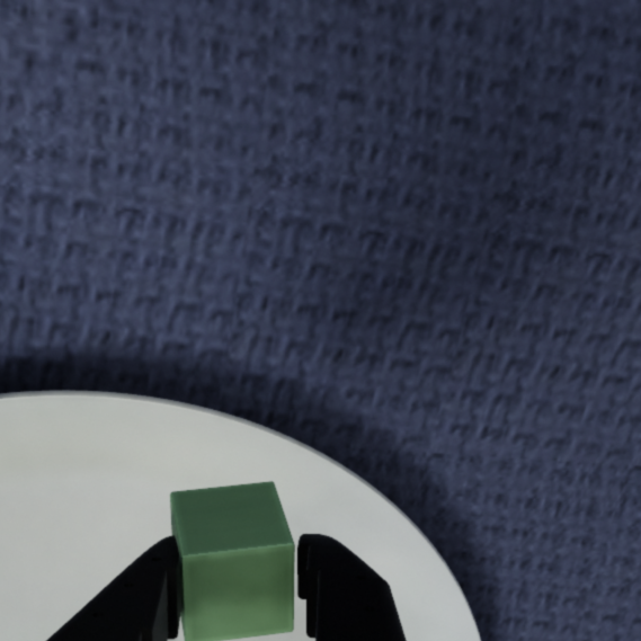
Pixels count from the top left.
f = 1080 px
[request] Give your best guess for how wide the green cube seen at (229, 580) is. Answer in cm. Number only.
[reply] 2.0
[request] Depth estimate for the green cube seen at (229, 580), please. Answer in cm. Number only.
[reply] 18.9
